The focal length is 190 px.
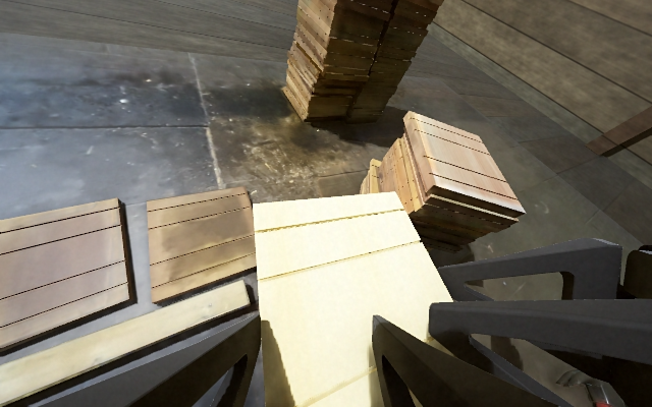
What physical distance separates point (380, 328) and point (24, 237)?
1.213 feet

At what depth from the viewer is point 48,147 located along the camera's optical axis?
27.4cm

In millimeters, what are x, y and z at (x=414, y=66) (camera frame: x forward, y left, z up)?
(1061, -484, 752)

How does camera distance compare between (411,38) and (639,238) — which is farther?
(639,238)

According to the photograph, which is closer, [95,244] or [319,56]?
[95,244]

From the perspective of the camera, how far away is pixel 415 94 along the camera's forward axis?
0.83 m

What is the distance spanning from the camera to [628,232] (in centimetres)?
68.7

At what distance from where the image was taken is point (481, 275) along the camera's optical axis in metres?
0.12

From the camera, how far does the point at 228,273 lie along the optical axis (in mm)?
244

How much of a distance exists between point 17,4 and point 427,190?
90.0cm

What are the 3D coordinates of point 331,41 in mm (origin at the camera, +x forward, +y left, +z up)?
(339, -10, 285)

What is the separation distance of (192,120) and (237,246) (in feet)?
0.95

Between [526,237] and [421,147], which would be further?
[526,237]

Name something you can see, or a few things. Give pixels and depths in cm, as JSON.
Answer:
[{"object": "brown grooved panel", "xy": [202, 240], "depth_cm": 25.6}, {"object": "light wooden bar", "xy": [118, 342], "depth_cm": 18.1}]

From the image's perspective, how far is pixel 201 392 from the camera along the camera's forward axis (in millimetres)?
46

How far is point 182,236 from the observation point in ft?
0.82

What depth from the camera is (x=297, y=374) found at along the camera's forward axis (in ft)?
0.27

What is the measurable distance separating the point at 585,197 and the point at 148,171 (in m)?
1.35
